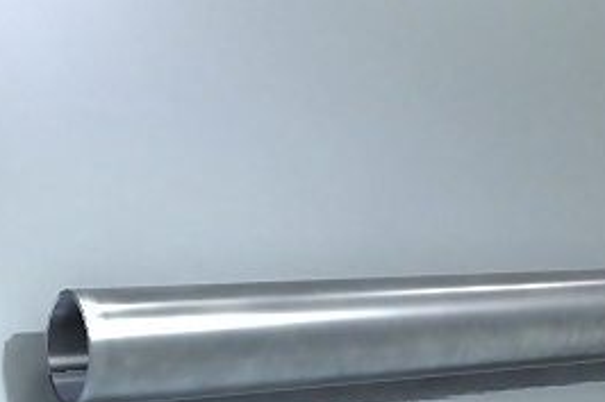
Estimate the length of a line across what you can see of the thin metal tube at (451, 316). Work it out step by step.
Actual size ≈ 2.0 cm
Edges: (449, 275), (454, 374)
Apparent size = √((454 - 449)² + (374 - 275)²) = 99 px
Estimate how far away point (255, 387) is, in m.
0.23
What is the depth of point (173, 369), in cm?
21.4
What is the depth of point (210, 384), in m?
0.22
